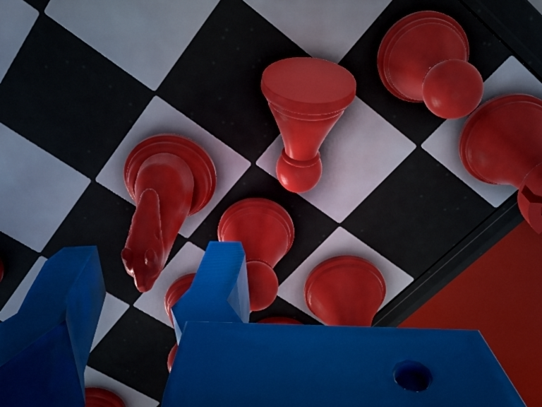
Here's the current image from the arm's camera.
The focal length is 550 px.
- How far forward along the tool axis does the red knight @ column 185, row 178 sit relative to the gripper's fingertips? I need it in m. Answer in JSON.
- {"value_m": 0.020}
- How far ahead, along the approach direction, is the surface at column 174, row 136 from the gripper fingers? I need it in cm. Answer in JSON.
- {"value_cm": 2.8}
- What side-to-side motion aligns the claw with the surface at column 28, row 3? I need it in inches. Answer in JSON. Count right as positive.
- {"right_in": -1.2}
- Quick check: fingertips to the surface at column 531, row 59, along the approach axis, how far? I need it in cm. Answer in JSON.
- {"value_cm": 3.1}
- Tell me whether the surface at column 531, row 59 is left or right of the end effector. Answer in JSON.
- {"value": "right"}
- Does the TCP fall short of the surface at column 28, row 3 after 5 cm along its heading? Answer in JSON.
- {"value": false}
